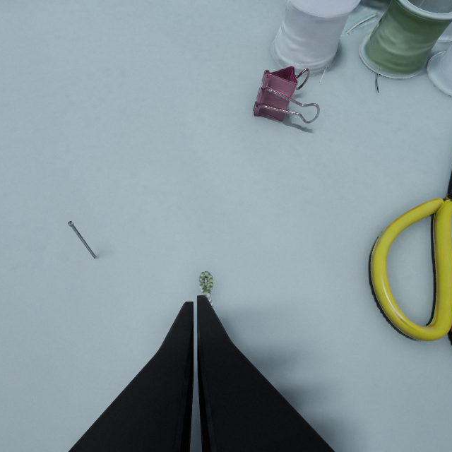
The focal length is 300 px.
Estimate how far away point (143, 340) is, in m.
0.157
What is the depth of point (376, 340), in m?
0.159
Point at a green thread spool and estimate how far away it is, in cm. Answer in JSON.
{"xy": [395, 39], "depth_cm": 21.0}
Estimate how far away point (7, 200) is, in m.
0.187
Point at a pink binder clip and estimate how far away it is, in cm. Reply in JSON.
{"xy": [278, 102], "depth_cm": 19.8}
